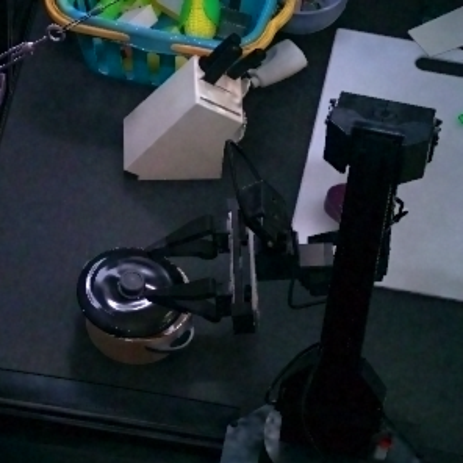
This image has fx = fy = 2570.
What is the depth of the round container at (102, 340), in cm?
279.9
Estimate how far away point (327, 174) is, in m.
2.878
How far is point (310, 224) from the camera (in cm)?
283.7
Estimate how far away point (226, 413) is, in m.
2.699
